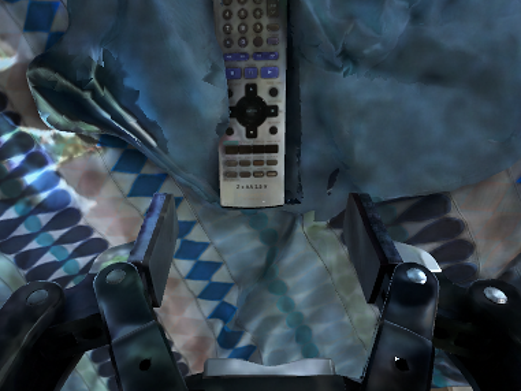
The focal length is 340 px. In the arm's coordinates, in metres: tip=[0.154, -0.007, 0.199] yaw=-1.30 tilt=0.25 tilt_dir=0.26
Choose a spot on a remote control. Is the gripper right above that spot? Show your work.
Remote control: pixel (256, 122)
Going straight down, the gripper lands at: (255, 137)
Error right in the image ≈ 0.000 m
Error up in the image ≈ 0.011 m
Image right, in the arm's axes = (cos(yaw), sin(yaw)) = (cos(-1.30), sin(-1.30)) = (0.267, -0.964)
Image up, in the arm's axes = (-sin(yaw), cos(yaw)) = (0.964, 0.267)
Move = error right × image right + error up × image up = 0.000 × (0.267, -0.964) + 0.011 × (0.964, 0.267) = (0.011, 0.003) m
Goal = tip + move = (0.154, -0.007) + (0.011, 0.003) = (0.165, -0.004) m
Length of the move = √(0.011² + 0.003²) = 0.011 m
Lined up (within 0.02 m)? 0.011 < 0.02, so yes
